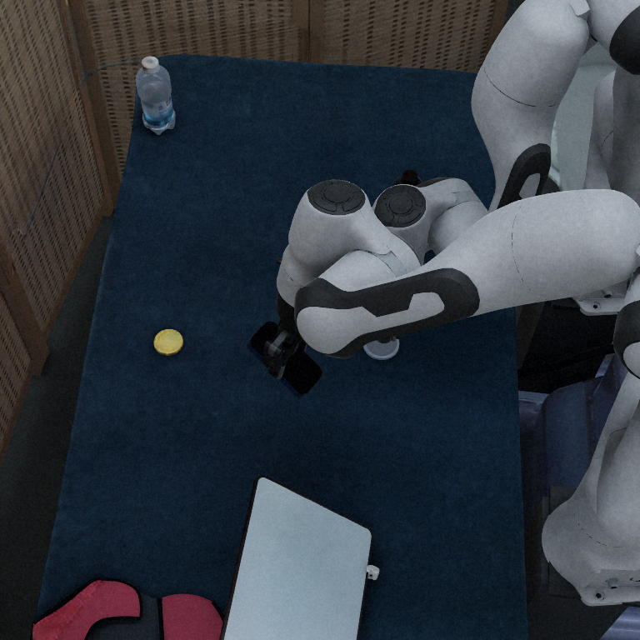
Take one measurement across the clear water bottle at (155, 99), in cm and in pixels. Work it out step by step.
Actual span ≈ 5.6 cm
Opposite edges: (140, 102), (171, 98)
Span in the image = √((171 - 140)² + (102 - 98)²) = 31 px
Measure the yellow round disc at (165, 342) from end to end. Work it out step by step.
Actual span ≈ 4.9 cm
Opposite edges: (153, 342), (183, 342)
Span in the image = 183 - 153 = 30 px
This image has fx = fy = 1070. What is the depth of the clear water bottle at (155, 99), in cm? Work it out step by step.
Distance = focal length · actual span / span in the image = 1070 · 5.6 / 31 = 193.3 cm
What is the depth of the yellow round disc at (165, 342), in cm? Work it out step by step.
Distance = focal length · actual span / span in the image = 1070 · 4.9 / 30 = 174.8 cm
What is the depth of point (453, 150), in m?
2.007
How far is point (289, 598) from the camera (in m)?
1.444
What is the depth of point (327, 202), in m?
1.274
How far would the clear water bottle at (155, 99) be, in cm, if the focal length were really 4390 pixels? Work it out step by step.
Distance = focal length · actual span / span in the image = 4390 · 5.6 / 31 = 793.0 cm
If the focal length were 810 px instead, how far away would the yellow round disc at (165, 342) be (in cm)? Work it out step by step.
Distance = focal length · actual span / span in the image = 810 · 4.9 / 30 = 132.3 cm
